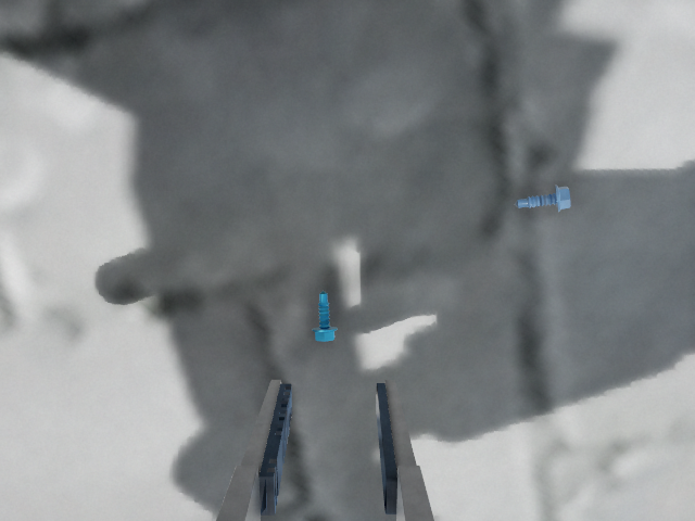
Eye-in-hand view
Input: What is the distance between the camera and the blue screw at (323, 332), in inches?
Output: 9.5 inches
Input: please estimate depth for the spot at (275, 384)
Measure in inches.
Output: 8.1 inches
Input: Tell me if the spot at (265, 407) is nearer to the camera than 3 inches.
Output: no
Input: How much distance separates the camera from the spot at (226, 509), in inches?
Output: 5.4 inches
Input: What's the camera depth reading for the spot at (404, 462), in inches?
Output: 6.3 inches
Input: Please compute the straight-line distance between the blue screw at (323, 332) and the spot at (226, 509). Measure in inches.
Output: 4.3 inches
